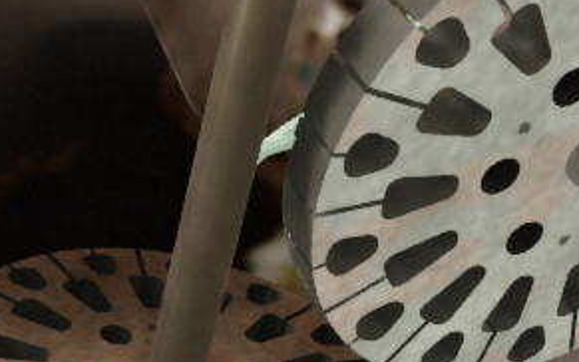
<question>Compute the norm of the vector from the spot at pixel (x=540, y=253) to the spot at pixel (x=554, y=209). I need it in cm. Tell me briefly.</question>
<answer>Somewhere around 1.3 cm.</answer>
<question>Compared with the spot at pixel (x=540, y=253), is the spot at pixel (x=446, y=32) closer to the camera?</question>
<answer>Yep.</answer>
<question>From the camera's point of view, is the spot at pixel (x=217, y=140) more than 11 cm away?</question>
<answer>Yep.</answer>
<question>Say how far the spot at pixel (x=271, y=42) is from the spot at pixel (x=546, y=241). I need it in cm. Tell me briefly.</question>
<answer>9.1 cm</answer>
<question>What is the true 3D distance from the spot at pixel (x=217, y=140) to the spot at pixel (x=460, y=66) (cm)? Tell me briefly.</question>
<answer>About 4.7 cm, straight-line.</answer>
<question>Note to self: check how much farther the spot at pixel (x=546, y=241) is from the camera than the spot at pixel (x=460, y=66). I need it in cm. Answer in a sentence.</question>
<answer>My estimate is 4.6 cm.</answer>
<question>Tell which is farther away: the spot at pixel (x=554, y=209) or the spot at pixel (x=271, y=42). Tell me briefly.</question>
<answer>Farther: the spot at pixel (x=554, y=209)</answer>
